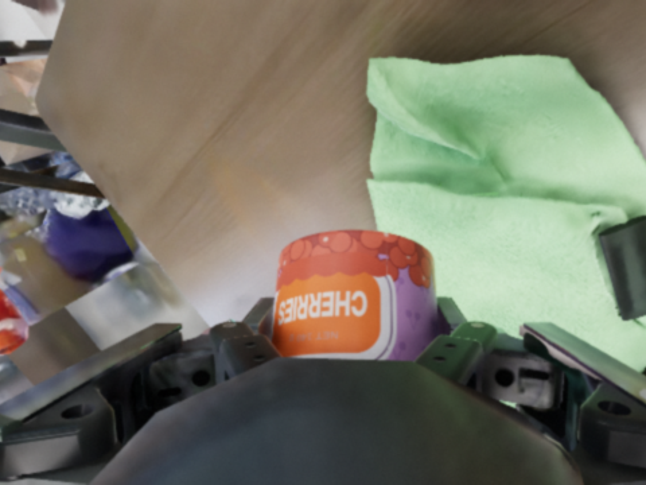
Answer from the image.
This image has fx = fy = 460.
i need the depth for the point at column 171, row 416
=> 2.2 in
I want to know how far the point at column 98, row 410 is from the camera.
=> 3.7 in
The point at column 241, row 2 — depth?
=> 10.5 in
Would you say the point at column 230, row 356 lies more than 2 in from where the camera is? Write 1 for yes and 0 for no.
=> 1
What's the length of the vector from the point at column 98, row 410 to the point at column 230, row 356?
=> 1.1 in
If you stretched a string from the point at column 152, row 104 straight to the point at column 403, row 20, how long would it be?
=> 8.2 in
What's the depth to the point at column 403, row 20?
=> 8.7 in
